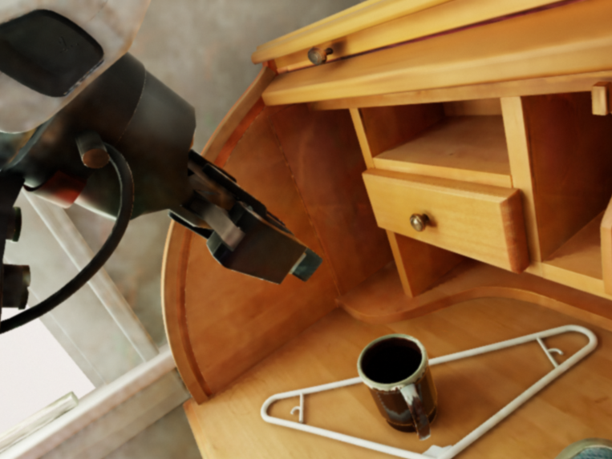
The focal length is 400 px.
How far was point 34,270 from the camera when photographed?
50.5cm

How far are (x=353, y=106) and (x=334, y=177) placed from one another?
14.8 centimetres

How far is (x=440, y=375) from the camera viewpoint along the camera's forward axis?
49.7 centimetres

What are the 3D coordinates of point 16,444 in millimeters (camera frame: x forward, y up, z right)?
(536, -287, -385)

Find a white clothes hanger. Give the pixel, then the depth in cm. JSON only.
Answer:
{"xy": [438, 454], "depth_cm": 41.0}

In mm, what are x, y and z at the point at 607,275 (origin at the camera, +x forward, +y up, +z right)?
(314, -36, 235)

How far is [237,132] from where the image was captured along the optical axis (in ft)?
1.775

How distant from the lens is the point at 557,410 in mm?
411

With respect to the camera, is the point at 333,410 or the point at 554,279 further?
the point at 333,410

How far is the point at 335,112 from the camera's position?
0.597 metres

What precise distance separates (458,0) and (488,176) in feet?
0.511

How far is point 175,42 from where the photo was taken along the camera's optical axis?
54.2cm

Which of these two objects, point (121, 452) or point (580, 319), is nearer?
point (580, 319)

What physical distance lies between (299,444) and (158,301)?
0.290m

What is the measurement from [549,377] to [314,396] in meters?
0.279

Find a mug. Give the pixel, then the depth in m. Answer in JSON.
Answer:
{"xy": [401, 372], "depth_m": 0.486}

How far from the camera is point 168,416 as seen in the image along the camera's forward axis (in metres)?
0.658

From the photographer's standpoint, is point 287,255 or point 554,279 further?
point 554,279

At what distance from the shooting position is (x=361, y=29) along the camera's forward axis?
349 millimetres
